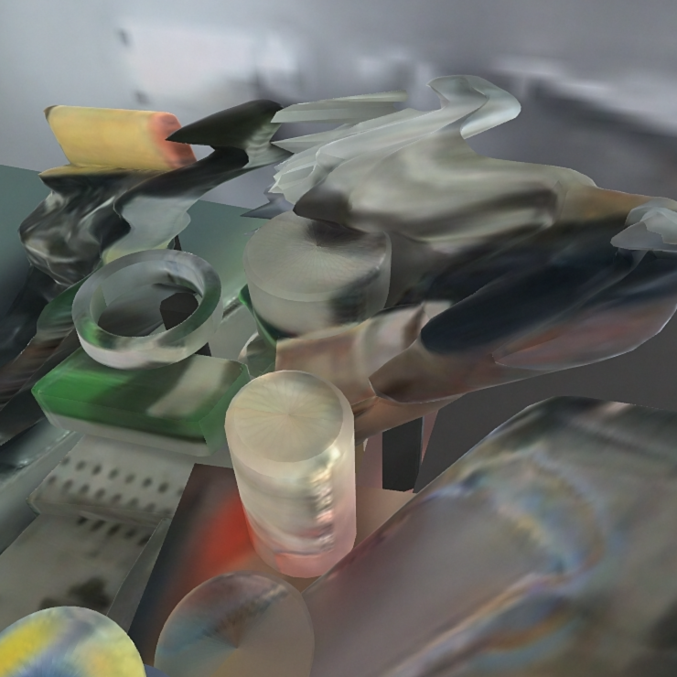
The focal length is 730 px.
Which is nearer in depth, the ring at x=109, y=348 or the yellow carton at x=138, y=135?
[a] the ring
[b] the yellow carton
a
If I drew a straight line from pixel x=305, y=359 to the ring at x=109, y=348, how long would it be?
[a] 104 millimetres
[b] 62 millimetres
a
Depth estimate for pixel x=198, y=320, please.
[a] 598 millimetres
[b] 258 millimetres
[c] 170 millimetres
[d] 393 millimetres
d
